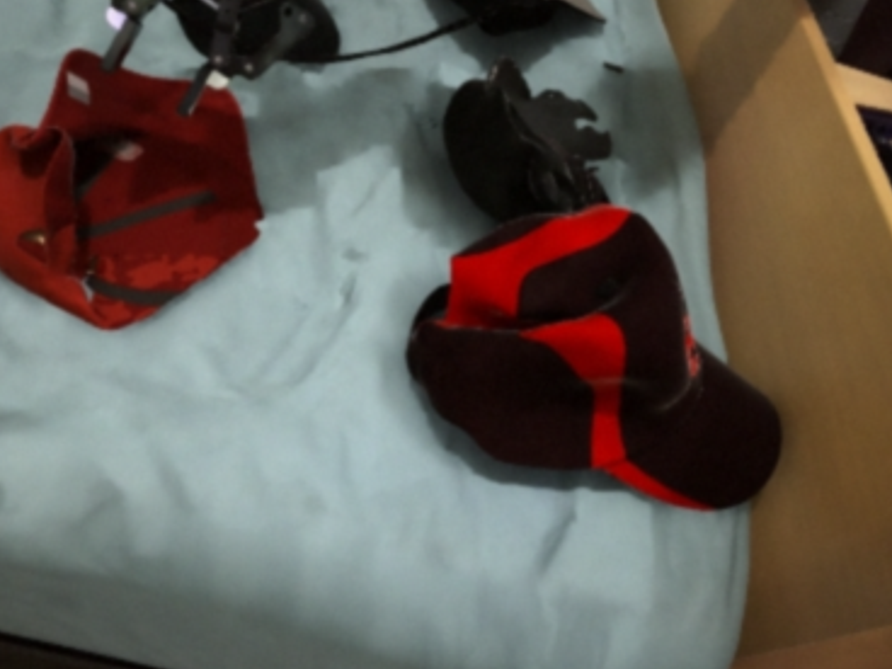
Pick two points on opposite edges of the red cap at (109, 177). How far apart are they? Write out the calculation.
True span ≈ 15.5 cm
Endpoints: (43, 117), (213, 272)
Apparent span = √((213 − 43)² + (272 − 117)²) = 230 px
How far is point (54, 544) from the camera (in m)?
0.39
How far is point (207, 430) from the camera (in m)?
0.40
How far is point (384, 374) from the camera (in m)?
0.46
